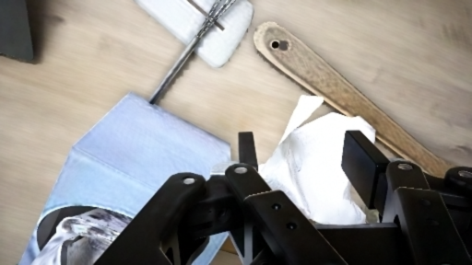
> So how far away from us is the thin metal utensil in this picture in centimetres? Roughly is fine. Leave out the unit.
30
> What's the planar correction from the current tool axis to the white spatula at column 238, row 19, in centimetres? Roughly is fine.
left 2, then up 5
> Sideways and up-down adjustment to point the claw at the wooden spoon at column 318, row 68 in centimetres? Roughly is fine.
right 5, then up 1
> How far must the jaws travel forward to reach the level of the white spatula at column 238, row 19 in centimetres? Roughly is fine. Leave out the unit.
16
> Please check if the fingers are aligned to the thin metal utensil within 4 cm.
No
